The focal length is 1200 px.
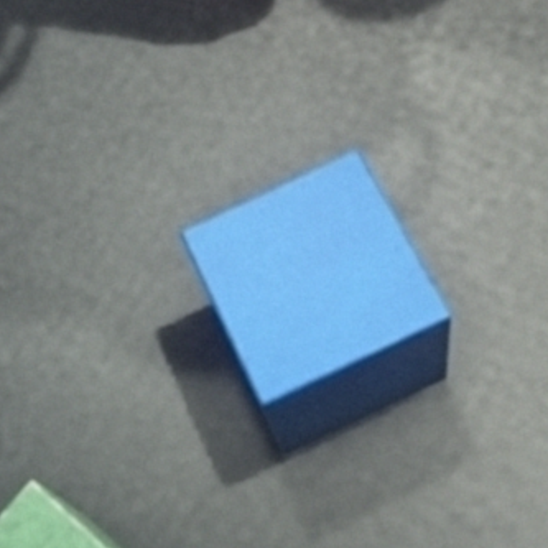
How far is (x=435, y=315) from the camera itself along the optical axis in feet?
0.54

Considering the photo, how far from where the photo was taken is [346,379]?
169 mm

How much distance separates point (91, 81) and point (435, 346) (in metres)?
0.09

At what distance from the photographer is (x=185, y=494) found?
0.624 ft

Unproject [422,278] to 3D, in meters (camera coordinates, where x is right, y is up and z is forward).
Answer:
(0.020, -0.001, 0.168)

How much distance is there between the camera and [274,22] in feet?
0.72

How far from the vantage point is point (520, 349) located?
19.3cm

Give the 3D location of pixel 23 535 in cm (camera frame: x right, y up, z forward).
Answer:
(-3.4, -3.5, 16.0)

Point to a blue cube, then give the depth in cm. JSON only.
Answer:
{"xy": [371, 334], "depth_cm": 16.5}

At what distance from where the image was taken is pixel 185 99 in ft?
0.71

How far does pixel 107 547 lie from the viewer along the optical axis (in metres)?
0.16

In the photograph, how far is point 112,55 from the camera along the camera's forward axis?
222 millimetres
